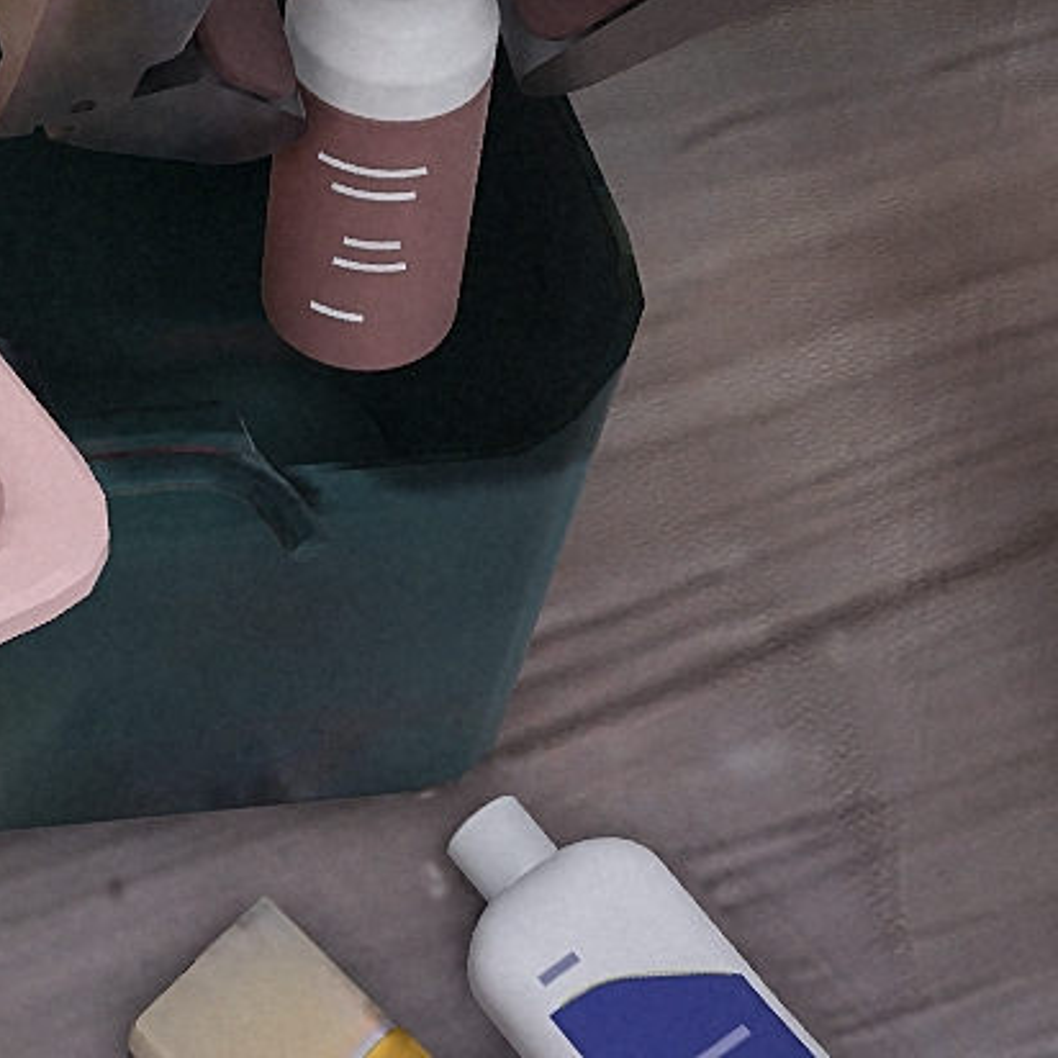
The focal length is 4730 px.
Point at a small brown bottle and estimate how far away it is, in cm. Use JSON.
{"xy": [391, 196], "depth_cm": 86.4}
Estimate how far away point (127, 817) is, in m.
0.975
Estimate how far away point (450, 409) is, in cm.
101.0
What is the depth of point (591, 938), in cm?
95.3
